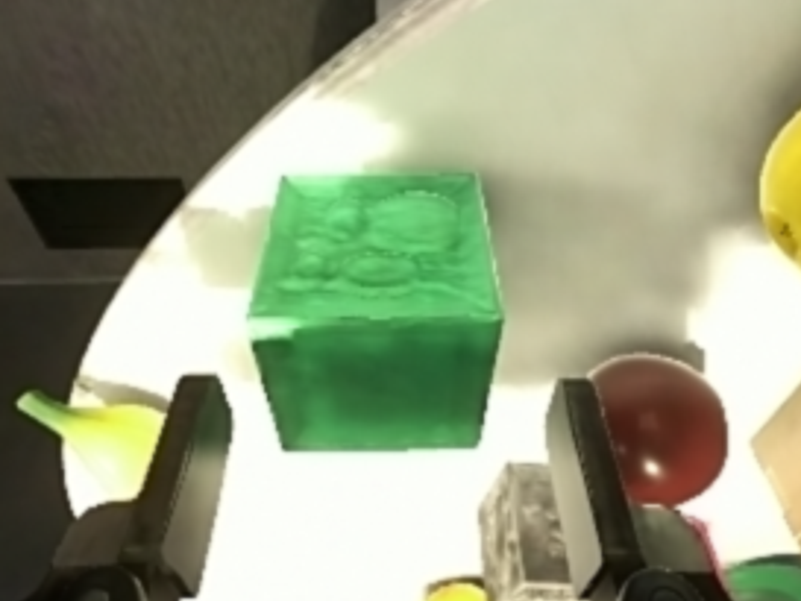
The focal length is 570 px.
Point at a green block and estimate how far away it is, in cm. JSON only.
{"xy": [371, 359], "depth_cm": 12.9}
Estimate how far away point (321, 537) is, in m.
0.338
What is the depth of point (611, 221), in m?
0.168
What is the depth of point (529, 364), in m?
0.218
